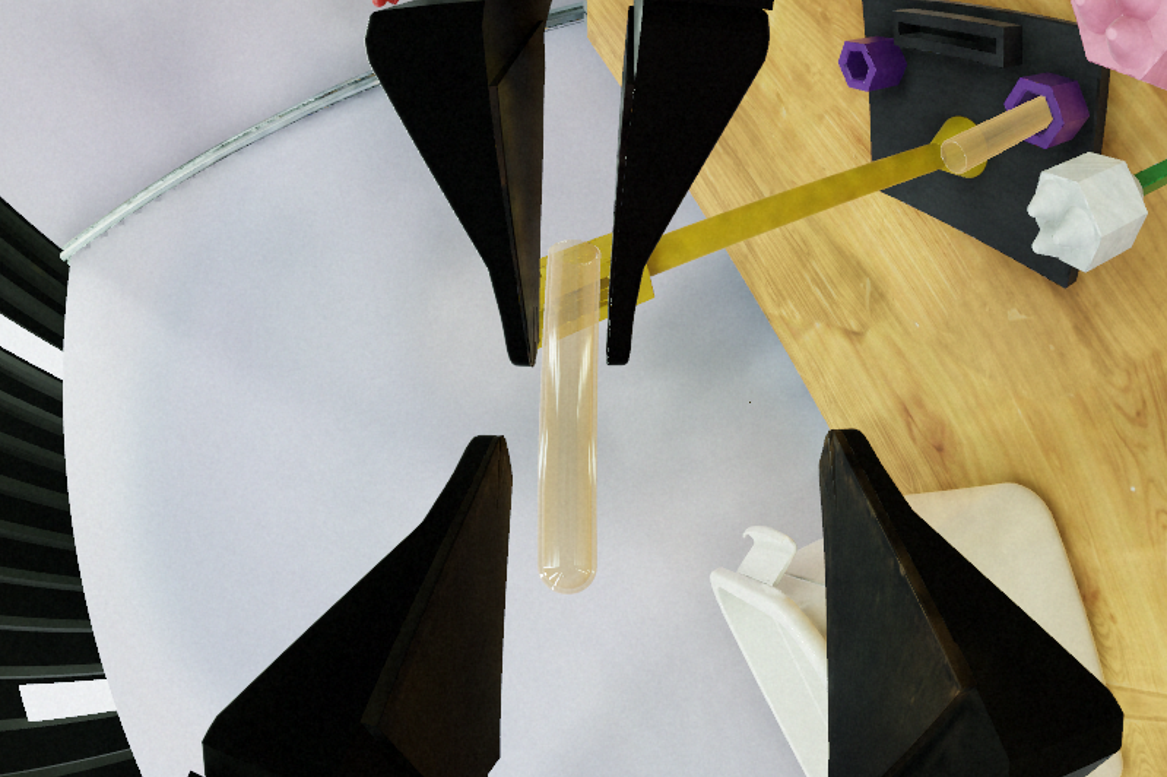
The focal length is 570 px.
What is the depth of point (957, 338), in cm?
31.9
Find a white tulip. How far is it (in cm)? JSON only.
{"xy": [1097, 221], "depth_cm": 7.9}
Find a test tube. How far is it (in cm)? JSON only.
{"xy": [555, 487], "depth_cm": 10.7}
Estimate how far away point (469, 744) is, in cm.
7.3
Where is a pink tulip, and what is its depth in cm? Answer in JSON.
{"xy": [1154, 25], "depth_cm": 5.1}
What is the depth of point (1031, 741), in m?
0.044
